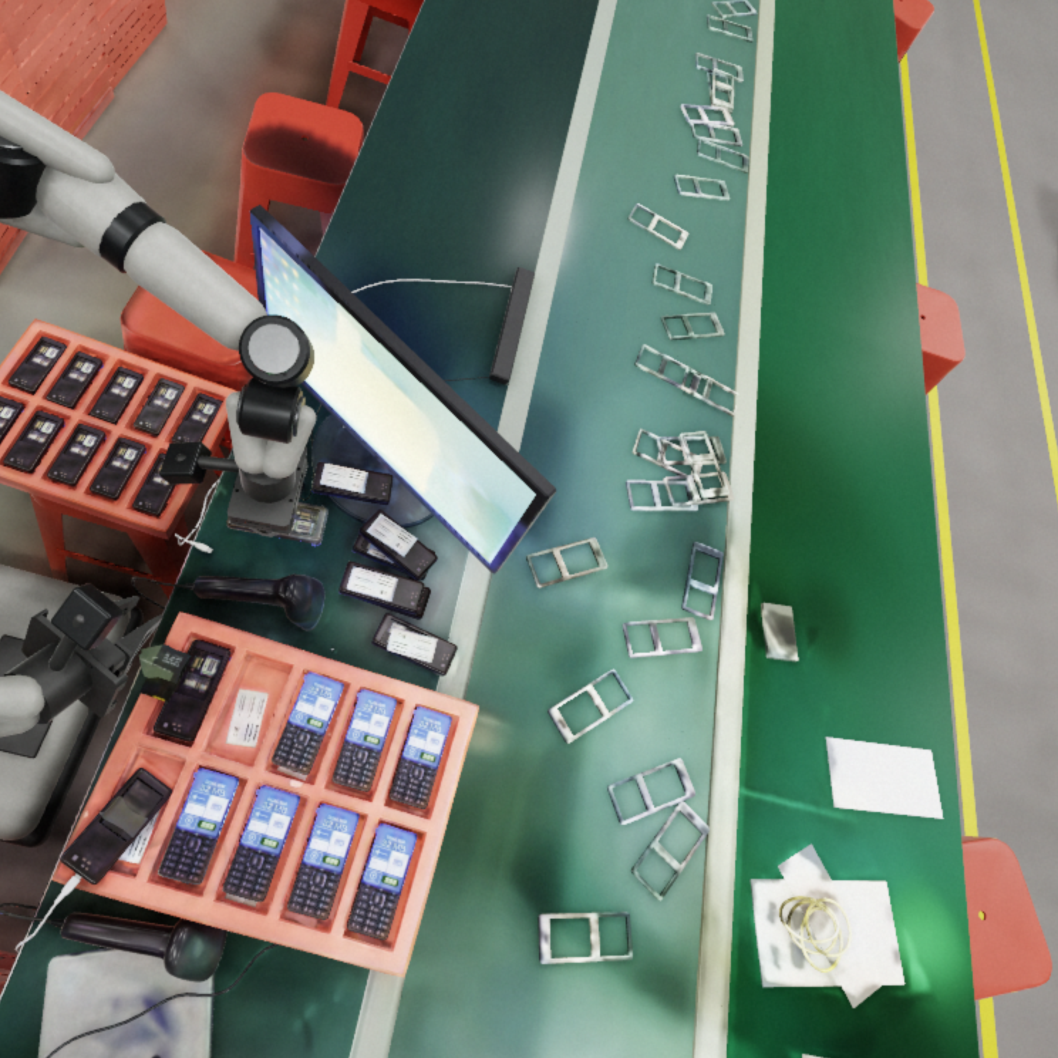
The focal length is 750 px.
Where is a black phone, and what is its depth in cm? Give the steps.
Location: (191, 707)
Edge pixels: (172, 737), (213, 644)
Size in pixels = sqrt((213 - 172)^2 + (737 - 644)^2) = 102 px
True size ≈ 11.2 cm
Depth = focal length * true size / size in pixels = 750 * 11.2 / 102 = 82.4 cm
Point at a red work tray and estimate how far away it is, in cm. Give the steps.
Location: (229, 727)
Edge pixels: (115, 746), (442, 839)
Size in pixels = sqrt((442 - 115)^2 + (839 - 746)^2) = 340 px
True size ≈ 38.2 cm
Depth = focal length * true size / size in pixels = 750 * 38.2 / 340 = 84.3 cm
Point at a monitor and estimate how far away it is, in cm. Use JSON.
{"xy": [458, 482], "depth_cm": 93.8}
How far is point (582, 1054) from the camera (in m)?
0.901
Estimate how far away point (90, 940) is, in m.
0.787
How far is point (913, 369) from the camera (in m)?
1.551
